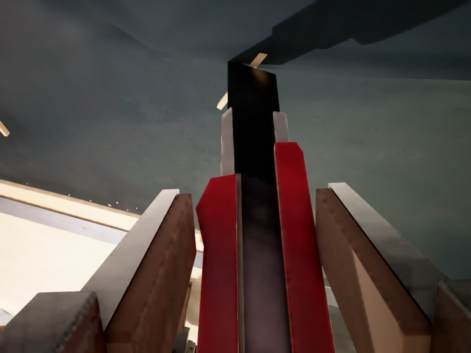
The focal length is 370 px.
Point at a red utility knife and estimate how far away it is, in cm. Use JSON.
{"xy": [275, 271], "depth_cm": 8.3}
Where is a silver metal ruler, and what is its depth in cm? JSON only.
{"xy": [52, 217], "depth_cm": 27.5}
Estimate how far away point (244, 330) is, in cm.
7.6
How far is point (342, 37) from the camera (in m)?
0.106
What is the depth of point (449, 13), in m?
0.091
